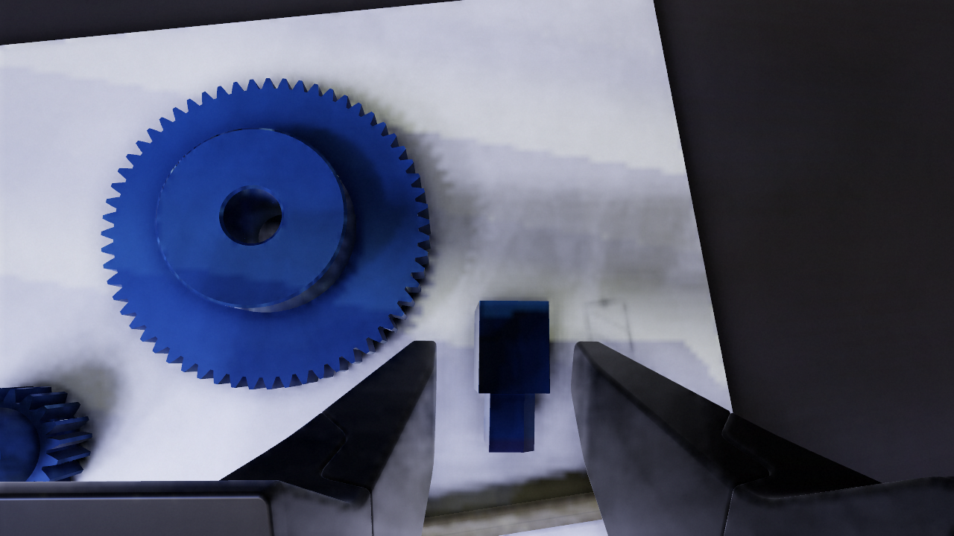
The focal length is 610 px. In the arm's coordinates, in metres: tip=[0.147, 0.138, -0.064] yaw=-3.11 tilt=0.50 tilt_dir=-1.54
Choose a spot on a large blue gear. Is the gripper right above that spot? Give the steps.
Large blue gear: at (235, 310)
Spot straight below the gripper: (497, 368)
Gap right in the image ≈ -0.051 m
Gap up in the image ≈ 0.012 m
Image right, in the arm's axes = (cos(yaw), sin(yaw)) = (cos(-3.11), sin(-3.11)) = (-1.000, -0.032)
Image up, in the arm's axes = (-sin(yaw), cos(yaw)) = (0.032, -1.000)
Move = gap right * image right + gap up * image up = -0.051 * (-1.000, -0.032) + 0.012 * (0.032, -1.000) = (0.051, -0.010) m
New position = tip + move = (0.147, 0.138) + (0.051, -0.010) = (0.198, 0.128) m
Length of the move = sqrt(0.051^2 + (-0.010)^2) = 0.052 m
Lined up (within 0.02 m)? 0.052 >= 0.02, so no
